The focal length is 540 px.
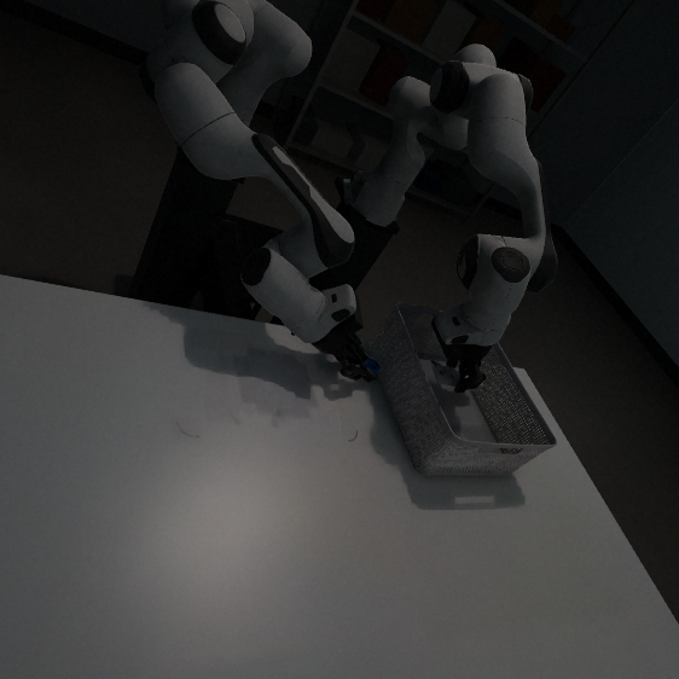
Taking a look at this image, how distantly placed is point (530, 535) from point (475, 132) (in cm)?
77.1

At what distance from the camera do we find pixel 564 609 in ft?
3.079

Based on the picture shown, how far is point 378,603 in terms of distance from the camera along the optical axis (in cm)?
77.5

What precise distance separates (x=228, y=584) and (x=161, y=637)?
10.0 centimetres

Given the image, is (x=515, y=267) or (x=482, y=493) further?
(x=482, y=493)

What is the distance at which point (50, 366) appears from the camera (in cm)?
77.8

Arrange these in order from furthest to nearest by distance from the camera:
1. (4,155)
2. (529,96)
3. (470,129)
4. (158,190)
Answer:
(158,190) → (4,155) → (529,96) → (470,129)

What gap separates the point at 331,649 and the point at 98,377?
495 millimetres

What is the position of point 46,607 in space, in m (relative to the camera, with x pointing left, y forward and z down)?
(0.310, 0.584, 0.283)

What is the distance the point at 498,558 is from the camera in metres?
0.944

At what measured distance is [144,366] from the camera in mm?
858

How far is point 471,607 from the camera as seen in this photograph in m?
0.848

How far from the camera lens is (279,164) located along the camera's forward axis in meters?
0.891

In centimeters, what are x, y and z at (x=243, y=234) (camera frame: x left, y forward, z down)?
(32.2, 181.5, -35.2)

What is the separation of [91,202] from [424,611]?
6.904 ft

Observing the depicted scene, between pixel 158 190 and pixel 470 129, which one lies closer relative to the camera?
pixel 470 129

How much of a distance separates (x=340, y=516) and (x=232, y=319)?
0.418 m

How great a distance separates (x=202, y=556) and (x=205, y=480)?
10.9 centimetres

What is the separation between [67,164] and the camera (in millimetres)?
2354

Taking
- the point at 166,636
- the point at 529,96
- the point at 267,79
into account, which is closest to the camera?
the point at 166,636

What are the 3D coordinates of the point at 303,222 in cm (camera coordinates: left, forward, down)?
(6.1, 92.9, -20.1)

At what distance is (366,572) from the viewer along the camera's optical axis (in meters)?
0.800

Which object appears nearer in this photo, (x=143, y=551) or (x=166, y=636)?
(x=166, y=636)
